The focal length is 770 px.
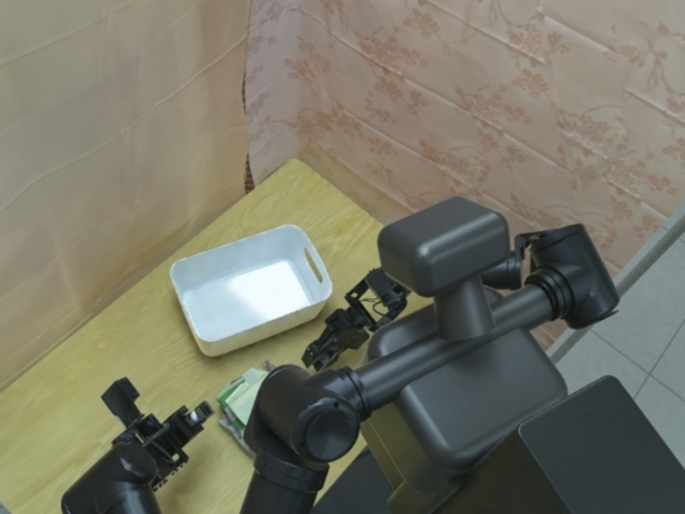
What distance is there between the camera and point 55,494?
1424mm

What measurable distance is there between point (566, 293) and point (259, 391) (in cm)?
44.5

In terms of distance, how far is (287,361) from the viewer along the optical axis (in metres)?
1.634

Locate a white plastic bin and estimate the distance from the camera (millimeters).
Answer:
(216, 299), 1680 millimeters

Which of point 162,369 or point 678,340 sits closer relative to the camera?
point 162,369

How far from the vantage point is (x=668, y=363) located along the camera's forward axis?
8.694ft

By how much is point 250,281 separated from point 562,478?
1.021m

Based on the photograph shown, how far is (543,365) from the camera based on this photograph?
103.9cm

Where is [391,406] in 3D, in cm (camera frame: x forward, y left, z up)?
(101.6, -6.5, -19.8)

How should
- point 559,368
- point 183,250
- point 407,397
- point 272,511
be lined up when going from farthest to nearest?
point 559,368 → point 183,250 → point 407,397 → point 272,511

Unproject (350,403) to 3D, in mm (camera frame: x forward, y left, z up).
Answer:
(919, -10, -175)

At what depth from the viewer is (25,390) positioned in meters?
1.515

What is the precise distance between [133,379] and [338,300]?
0.472m

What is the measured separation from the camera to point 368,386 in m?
0.975

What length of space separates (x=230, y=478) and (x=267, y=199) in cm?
66.8

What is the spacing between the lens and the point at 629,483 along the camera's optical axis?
32.27 inches

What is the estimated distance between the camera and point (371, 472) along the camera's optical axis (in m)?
2.059

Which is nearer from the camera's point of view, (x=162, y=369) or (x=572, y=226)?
(x=572, y=226)
